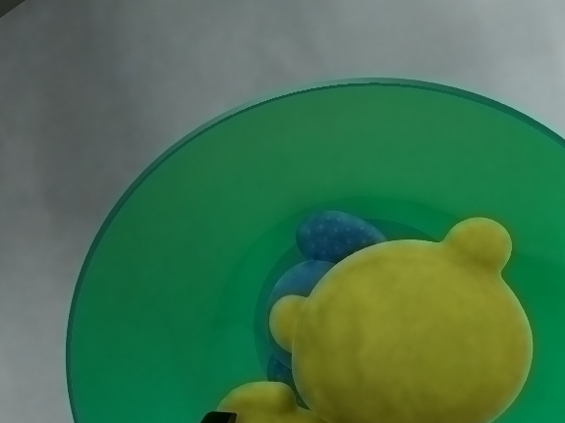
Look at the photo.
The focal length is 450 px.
<question>depth check: the point at (483, 400) beyond the point at (203, 84)?</question>
<answer>No.</answer>
<question>camera to the point at (35, 72) distance pls</question>
<answer>189 mm.</answer>
<question>Give the depth of the point at (385, 395) relative to the camera.</question>
<answer>66 mm.</answer>
<question>Less than 260 mm from the camera: is that where the point at (124, 113) is?</question>
<answer>Yes.</answer>
